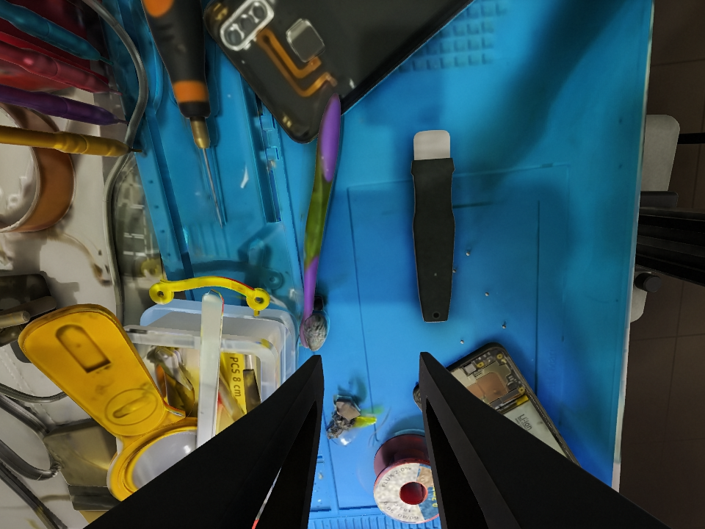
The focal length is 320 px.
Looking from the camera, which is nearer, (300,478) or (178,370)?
(300,478)

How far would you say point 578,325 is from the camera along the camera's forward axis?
0.706 feet

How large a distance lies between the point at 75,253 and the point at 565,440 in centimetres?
37.8

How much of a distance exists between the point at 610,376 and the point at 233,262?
27.8cm

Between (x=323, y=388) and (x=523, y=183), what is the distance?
6.78 inches

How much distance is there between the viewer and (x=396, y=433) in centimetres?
24.4

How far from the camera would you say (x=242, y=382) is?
212 mm

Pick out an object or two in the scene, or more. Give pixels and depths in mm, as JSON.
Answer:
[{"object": "yellow magnifier", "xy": [136, 415], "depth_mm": 190}, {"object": "red screwdriver", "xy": [58, 71], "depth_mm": 153}, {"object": "brown tape roll", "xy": [54, 170], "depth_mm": 205}]

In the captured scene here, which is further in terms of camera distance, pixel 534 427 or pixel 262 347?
pixel 534 427

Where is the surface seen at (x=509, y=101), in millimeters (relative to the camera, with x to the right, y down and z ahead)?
(93, -97, 187)

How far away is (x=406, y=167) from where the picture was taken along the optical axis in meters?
0.20

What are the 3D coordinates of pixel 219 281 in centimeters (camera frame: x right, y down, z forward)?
(-8.0, 1.0, 20.0)

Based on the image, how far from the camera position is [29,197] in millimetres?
223

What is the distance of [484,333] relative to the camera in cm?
22.1

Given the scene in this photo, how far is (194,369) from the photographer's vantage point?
0.22m

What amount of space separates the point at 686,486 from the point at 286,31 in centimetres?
171.0

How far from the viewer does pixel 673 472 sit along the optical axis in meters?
1.03
